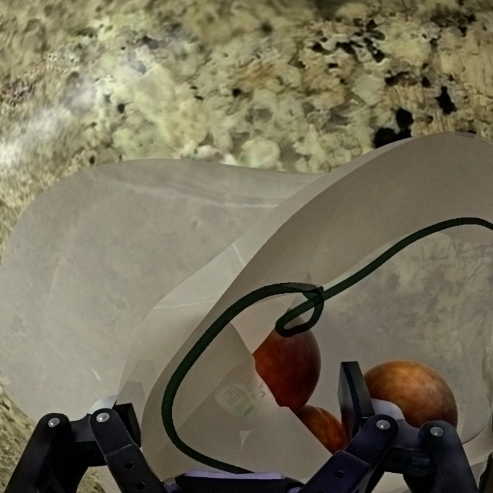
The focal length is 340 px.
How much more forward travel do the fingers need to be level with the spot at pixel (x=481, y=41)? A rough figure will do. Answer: Around 0.04 m.
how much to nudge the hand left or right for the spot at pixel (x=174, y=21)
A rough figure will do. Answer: Left by 0.04 m.
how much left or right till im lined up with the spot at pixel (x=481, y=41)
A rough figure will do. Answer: Right by 0.13 m.
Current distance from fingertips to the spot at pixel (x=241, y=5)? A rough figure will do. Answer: Around 0.18 m.
